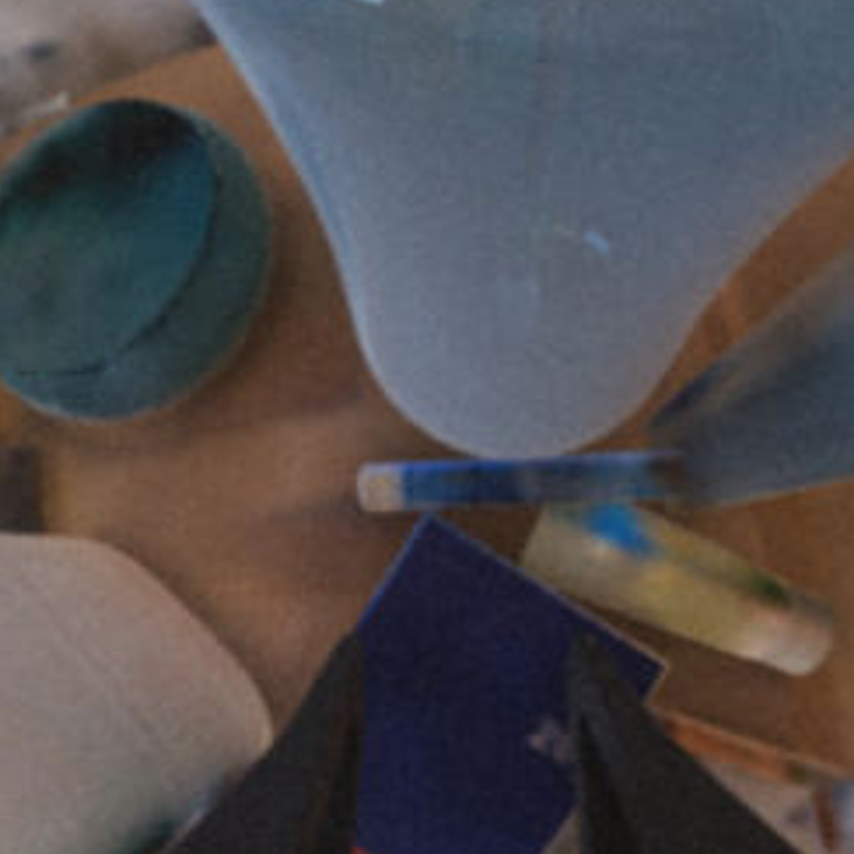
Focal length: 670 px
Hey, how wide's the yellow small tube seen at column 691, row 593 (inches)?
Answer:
Just about 0.9 in.
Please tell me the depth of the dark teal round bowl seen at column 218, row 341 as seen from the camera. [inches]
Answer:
6.2 in or so.
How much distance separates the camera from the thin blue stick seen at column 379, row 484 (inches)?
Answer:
5.9 in, roughly.
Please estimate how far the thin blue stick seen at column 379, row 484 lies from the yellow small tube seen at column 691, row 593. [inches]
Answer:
Somewhere around 2.9 in.
